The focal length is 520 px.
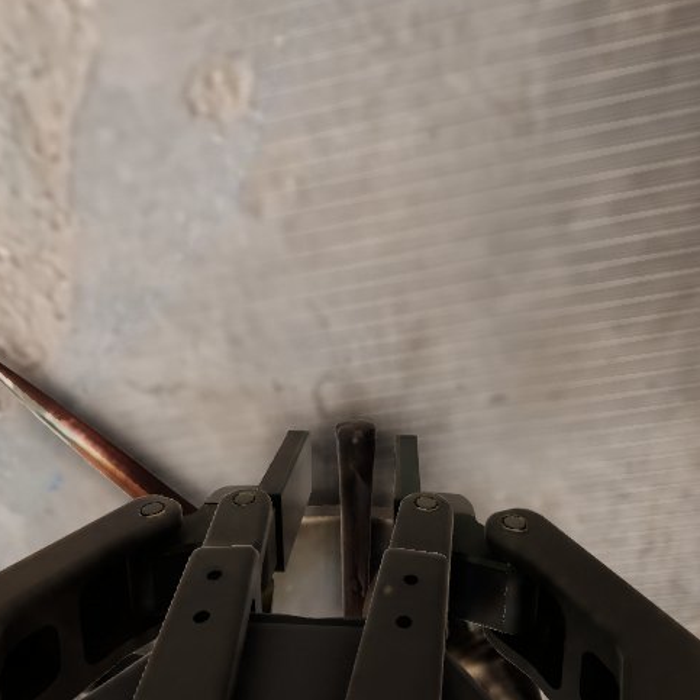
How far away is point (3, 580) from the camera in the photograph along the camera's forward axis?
0.321 feet

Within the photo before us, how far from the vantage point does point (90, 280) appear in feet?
0.513

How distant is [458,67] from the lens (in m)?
0.122

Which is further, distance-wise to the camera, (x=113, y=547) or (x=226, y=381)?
(x=226, y=381)

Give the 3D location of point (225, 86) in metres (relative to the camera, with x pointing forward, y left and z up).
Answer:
(0.129, 0.032, 0.067)

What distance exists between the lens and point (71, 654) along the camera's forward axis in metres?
0.103

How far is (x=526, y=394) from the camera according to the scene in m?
0.158

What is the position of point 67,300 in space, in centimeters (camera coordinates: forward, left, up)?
(16.0, 8.4, 1.5)

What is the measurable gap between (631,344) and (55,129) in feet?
0.556

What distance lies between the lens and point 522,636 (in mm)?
111

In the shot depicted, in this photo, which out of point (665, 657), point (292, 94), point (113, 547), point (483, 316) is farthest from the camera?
point (483, 316)

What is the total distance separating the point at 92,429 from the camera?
0.571 ft

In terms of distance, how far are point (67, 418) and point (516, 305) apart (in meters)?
0.142

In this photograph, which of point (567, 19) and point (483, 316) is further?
point (483, 316)

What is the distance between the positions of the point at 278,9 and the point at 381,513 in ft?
0.484

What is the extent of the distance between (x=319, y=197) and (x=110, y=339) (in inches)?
3.11

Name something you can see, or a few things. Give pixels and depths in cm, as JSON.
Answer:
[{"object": "dark chisel", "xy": [358, 499], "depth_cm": 16.0}]

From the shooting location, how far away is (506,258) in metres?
0.141
